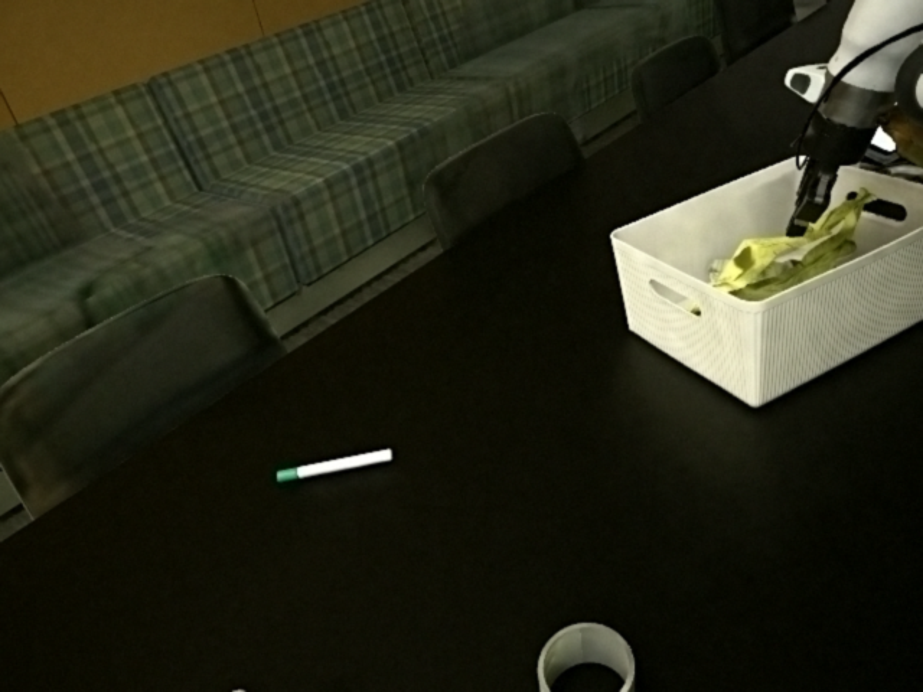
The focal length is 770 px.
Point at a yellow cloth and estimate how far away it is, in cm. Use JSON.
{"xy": [747, 257], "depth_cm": 106.7}
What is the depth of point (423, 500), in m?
0.952
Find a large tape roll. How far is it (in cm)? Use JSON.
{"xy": [563, 652], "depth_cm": 71.1}
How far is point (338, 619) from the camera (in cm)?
82.5
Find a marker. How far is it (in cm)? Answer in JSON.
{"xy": [372, 459], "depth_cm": 101.8}
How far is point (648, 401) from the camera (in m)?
1.033
